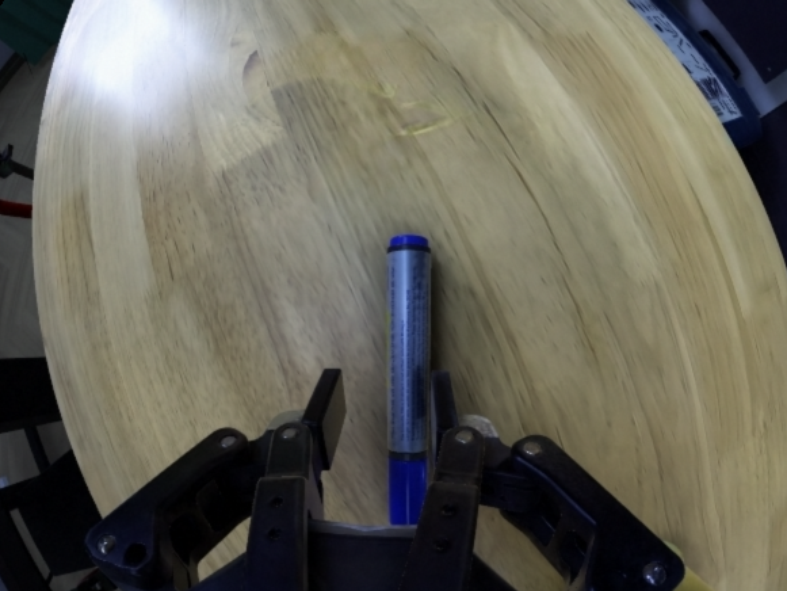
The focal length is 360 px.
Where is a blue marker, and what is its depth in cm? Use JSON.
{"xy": [401, 365], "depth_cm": 14.2}
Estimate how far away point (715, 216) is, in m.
0.159
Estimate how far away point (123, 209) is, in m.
0.167
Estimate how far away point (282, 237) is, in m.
0.164
